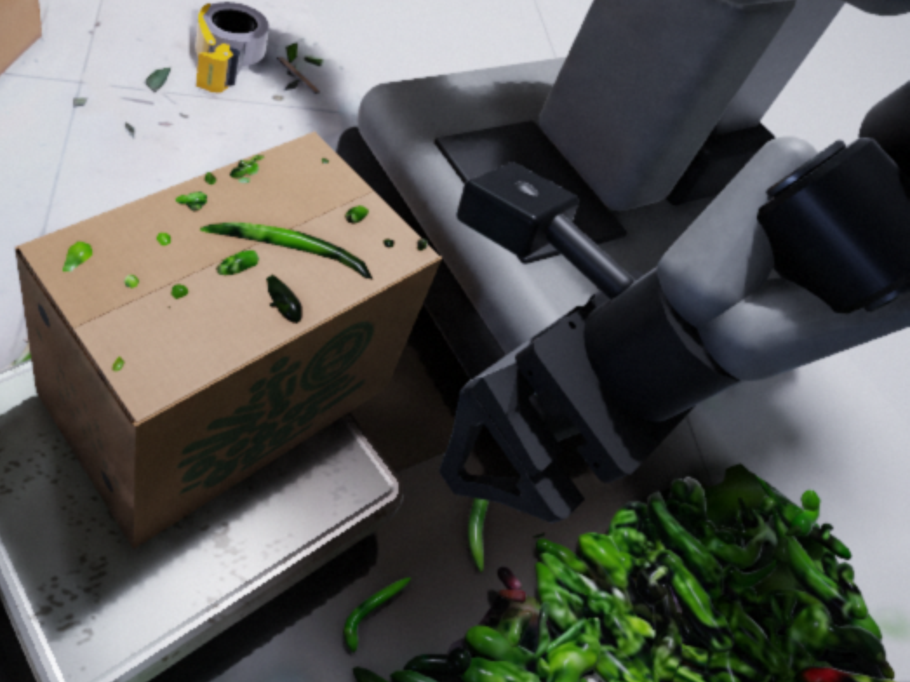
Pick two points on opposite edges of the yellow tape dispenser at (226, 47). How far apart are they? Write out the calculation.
Actual span ≈ 10.9 cm
Edge pixels: (194, 44), (264, 52)
Span in pixels = sqrt((264 - 194)^2 + (52 - 44)^2) = 70 px
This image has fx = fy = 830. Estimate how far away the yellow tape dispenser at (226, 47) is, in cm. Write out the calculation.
Distance from the camera = focal length * actual span / span in pixels = 830 * 10.9 / 70 = 129.2 cm
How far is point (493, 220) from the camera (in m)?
0.381
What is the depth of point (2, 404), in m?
0.760
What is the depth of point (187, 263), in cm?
64.5
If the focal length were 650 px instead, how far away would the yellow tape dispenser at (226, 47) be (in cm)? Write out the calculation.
Distance from the camera = focal length * actual span / span in pixels = 650 * 10.9 / 70 = 101.2 cm
